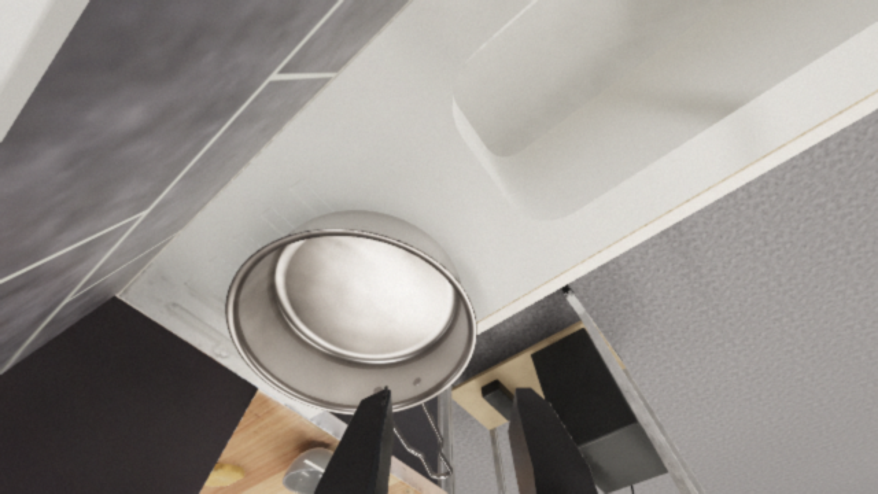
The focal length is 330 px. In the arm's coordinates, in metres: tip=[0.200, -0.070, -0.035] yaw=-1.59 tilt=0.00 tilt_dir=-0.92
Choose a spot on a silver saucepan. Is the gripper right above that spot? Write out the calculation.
Silver saucepan: pixel (366, 299)
Where the gripper would land: (449, 318)
Offset right in the picture ≈ -0.040 m
Offset up in the picture ≈ 0.011 m
Picture right, in the arm's axes = (cos(yaw), sin(yaw)) = (cos(-1.59), sin(-1.59)) = (-0.019, -1.000)
Picture up, in the arm's axes = (-sin(yaw), cos(yaw)) = (1.000, -0.019)
Move = offset right * picture right + offset up * picture up = -0.040 * (-0.019, -1.000) + 0.011 * (1.000, -0.019) = (0.012, 0.040) m
Goal = tip + move = (0.200, -0.070) + (0.012, 0.040) = (0.212, -0.030) m
Length of the move = sqrt(0.012^2 + 0.040^2) = 0.042 m
Lined up (within 0.02 m)? 0.042 >= 0.02, so no
